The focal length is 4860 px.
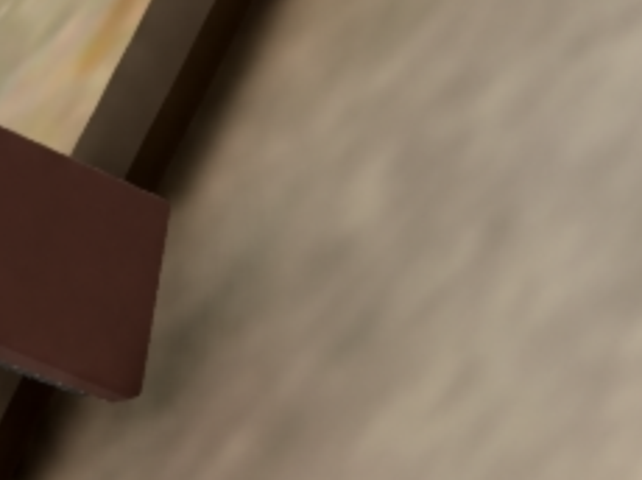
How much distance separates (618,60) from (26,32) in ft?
0.493

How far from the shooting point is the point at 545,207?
441mm

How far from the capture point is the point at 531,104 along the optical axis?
458 millimetres

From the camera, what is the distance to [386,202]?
47.0 centimetres

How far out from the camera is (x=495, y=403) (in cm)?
42.4

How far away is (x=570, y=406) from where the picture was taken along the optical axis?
412 mm

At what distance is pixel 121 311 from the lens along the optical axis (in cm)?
47.7

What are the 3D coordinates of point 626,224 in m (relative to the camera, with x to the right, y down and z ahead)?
(0.027, -0.001, 0.426)

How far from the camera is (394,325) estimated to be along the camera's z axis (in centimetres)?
45.0

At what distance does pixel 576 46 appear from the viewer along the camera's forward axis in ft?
1.504

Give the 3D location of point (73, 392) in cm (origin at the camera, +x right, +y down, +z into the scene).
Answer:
(-2.4, 1.5, 48.1)

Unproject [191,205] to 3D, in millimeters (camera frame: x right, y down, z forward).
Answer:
(-14, -4, 508)

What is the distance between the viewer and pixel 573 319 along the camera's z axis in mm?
422
